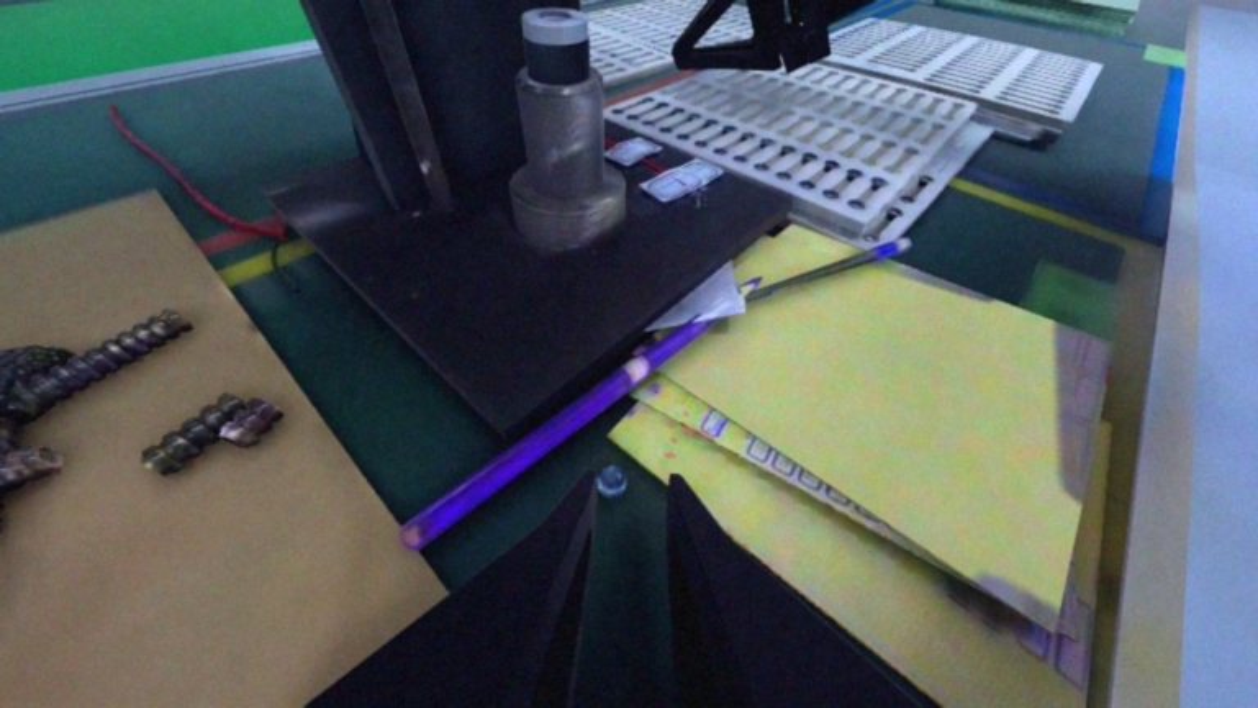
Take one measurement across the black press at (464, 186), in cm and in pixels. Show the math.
Actual size ≈ 13.8 cm
Opposite edges: (358, 293), (589, 61)
Apparent size = √((589 − 358)² + (293 − 61)²) = 327 px
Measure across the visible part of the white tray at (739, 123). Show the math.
Actual size ≈ 21.8 cm
Opposite edges: (632, 96), (921, 169)
Apparent size = √((921 − 632)² + (169 − 96)²) = 298 px
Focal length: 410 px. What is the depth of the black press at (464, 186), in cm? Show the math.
Distance from the camera = focal length × actual size / apparent size = 410 × 13.8 / 327 = 17.3 cm
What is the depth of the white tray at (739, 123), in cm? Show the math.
Distance from the camera = focal length × actual size / apparent size = 410 × 21.8 / 298 = 30.0 cm
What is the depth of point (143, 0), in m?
0.511
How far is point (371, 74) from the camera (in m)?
0.176
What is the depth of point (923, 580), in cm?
12.9
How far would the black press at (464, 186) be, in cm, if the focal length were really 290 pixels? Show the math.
Distance from the camera = focal length × actual size / apparent size = 290 × 13.8 / 327 = 12.2 cm
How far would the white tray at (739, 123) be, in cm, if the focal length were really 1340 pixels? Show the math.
Distance from the camera = focal length × actual size / apparent size = 1340 × 21.8 / 298 = 98.0 cm
